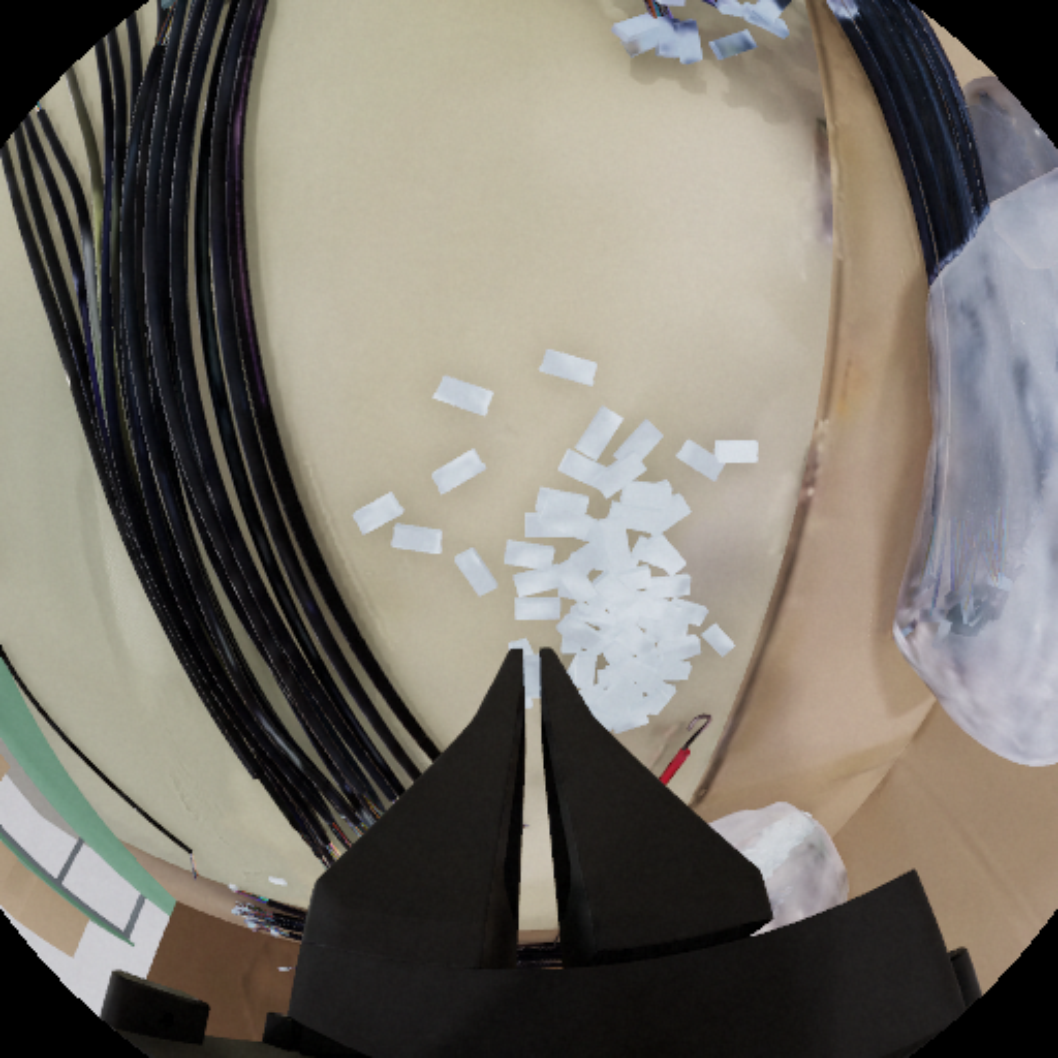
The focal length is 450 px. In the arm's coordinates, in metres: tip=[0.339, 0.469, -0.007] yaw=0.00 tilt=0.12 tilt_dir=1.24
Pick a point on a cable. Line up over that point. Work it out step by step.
Cable: pixel (412, 726)
Where the gripper would land: (526, 605)
Offset right in the picture ≈ -0.044 m
Offset up in the picture ≈ -0.051 m
Picture right, in the arm's axes = (cos(yaw), sin(yaw)) = (cos(0.00), sin(0.00)) = (1.000, 0.000)
Picture up, in the arm's axes = (-sin(yaw), cos(yaw)) = (0.000, 1.000)
Move = offset right × picture right + offset up × picture up = -0.044 × (1.000, 0.000) + (-0.051) × (0.000, 1.000) = (-0.044, -0.051) m
New position = tip + move = (0.339, 0.469) + (-0.044, -0.051) = (0.295, 0.418) m
Distance to move = √((-0.044)² + (-0.051)²) = 0.067 m
Lined up already (within 0.02 m)? 0.067 ≥ 0.02, so no
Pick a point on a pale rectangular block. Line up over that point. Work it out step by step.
Pale rectangular block: pixel (517, 556)
Where the gripper would land: (526, 605)
Offset right in the picture ≈ -0.003 m
Offset up in the picture ≈ 0.016 m
Picture right, in the arm's axes = (cos(yaw), sin(yaw)) = (cos(0.00), sin(0.00)) = (1.000, 0.000)
Picture up, in the arm's axes = (-sin(yaw), cos(yaw)) = (0.000, 1.000)
Move = offset right × picture right + offset up × picture up = -0.003 × (1.000, 0.000) + 0.016 × (0.000, 1.000) = (-0.003, 0.016) m
New position = tip + move = (0.339, 0.469) + (-0.003, 0.016) = (0.336, 0.485) m
Distance to move = √((-0.003)² + 0.016²) = 0.016 m
Lined up already (within 0.02 m)? 0.016 < 0.02, so yes
